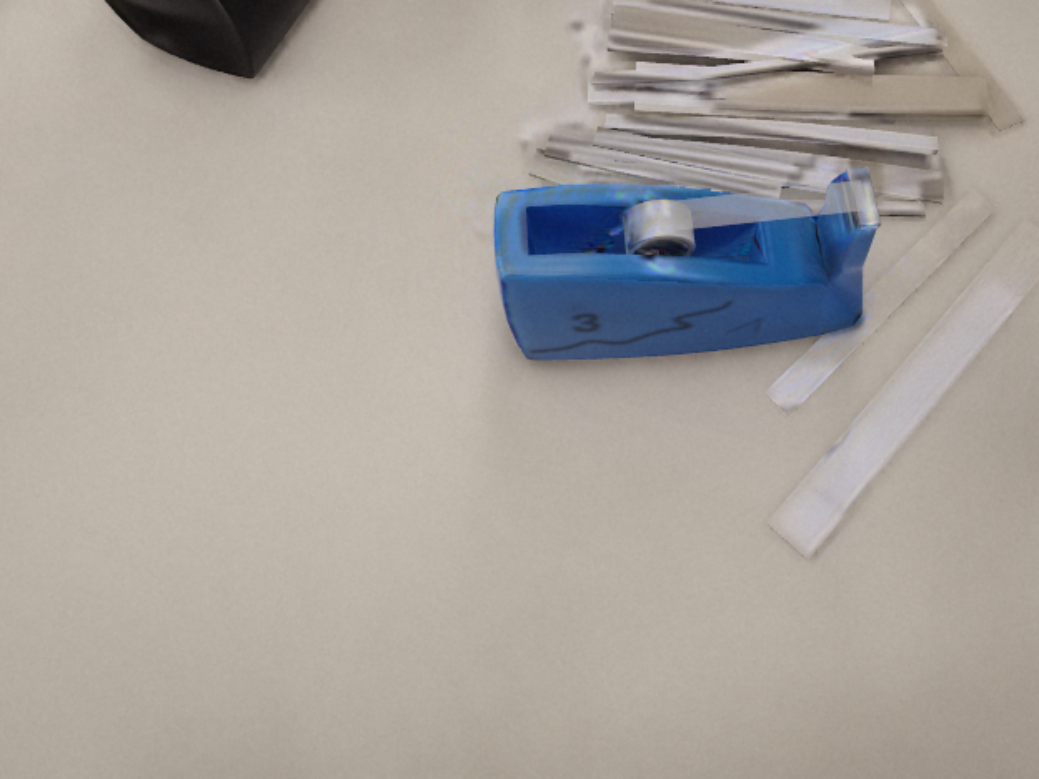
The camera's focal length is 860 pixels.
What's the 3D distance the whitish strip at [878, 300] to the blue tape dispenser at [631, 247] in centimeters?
17.4 cm

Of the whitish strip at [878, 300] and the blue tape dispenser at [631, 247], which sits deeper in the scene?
the whitish strip

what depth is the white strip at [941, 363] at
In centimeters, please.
51.6 cm

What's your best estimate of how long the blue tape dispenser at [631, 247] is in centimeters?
19.7 cm

